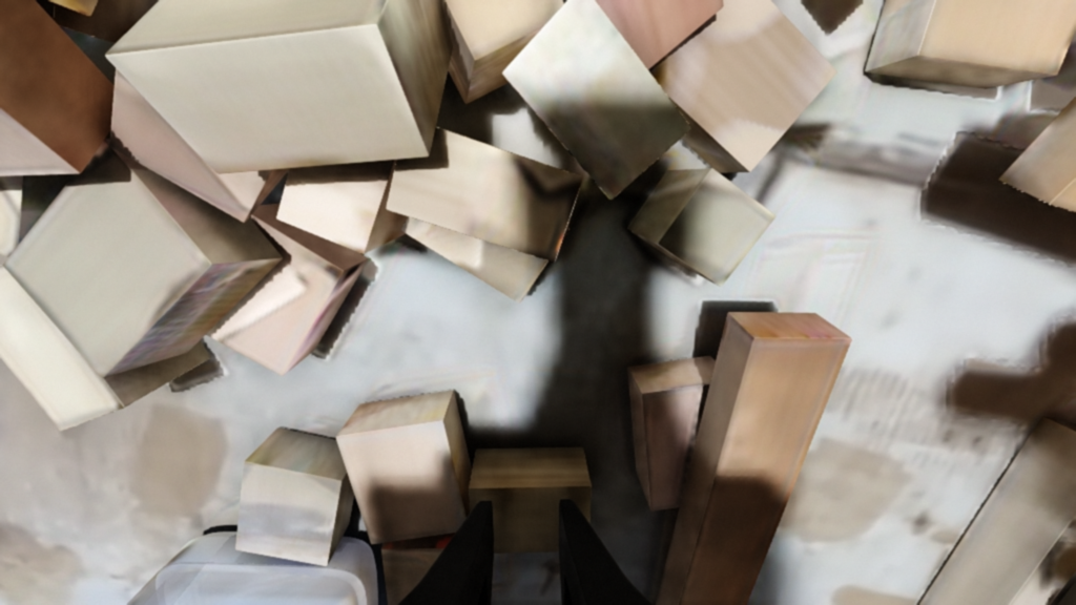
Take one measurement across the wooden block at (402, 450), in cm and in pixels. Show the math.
True span ≈ 3.5 cm
Opposite edges: (395, 398), (416, 537)
Span in the image = √((416 − 395)² + (537 − 398)²) = 141 px
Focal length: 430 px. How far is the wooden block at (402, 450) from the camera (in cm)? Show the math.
Distance = focal length × true span ÷ span in the image = 430 × 3.5 ÷ 141 = 10.7 cm
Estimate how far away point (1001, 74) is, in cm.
8.4
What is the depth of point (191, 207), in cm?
7.2
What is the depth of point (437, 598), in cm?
6.1
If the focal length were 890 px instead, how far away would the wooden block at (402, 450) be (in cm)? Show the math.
Distance = focal length × true span ÷ span in the image = 890 × 3.5 ÷ 141 = 22.1 cm
